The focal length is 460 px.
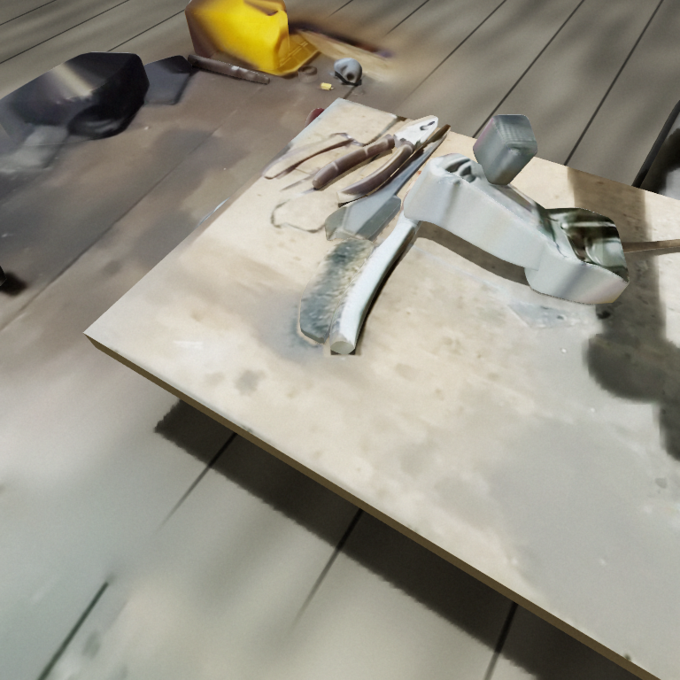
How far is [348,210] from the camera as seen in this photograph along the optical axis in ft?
1.59

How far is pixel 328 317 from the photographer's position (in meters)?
0.41

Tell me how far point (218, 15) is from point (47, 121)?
458 mm

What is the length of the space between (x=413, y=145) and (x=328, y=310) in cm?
24.9

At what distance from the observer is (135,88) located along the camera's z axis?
101.1cm

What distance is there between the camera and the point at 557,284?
0.42m

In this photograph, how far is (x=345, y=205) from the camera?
489mm

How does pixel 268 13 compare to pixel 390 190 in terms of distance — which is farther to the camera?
pixel 268 13

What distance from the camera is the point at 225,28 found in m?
1.08

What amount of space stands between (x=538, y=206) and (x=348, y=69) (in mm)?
827

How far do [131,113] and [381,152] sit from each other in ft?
2.46

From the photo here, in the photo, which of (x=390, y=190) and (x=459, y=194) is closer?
(x=459, y=194)

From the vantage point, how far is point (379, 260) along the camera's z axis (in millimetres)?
431

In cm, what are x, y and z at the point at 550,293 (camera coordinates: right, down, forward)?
(19.4, -4.3, 42.7)

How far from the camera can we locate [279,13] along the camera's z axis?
42.36 inches

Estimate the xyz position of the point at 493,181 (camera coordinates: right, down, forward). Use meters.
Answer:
(0.140, -0.145, 0.422)
